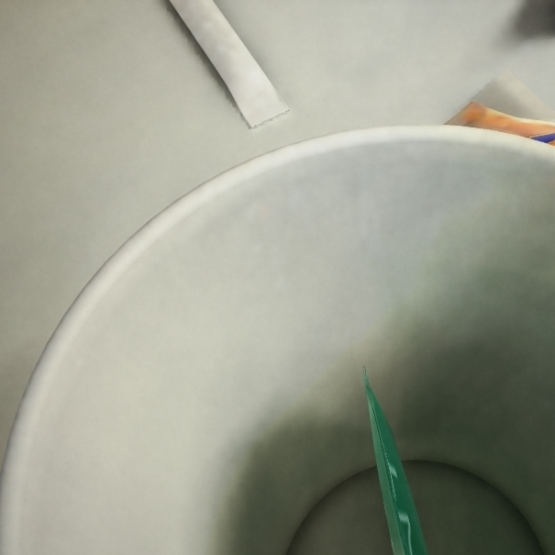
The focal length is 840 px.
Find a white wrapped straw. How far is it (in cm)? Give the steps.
Position in the image: (259, 105)
Opposite edges: (214, 65), (244, 45)
Apparent size = √((244 − 214)² + (65 − 45)²) = 36 px
Real size ≈ 1.4 cm
Distance = focal length × real size / apparent size = 840 × 1.4 / 36 = 32.7 cm
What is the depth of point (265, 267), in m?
0.119
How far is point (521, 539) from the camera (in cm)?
18.5
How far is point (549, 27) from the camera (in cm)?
33.5
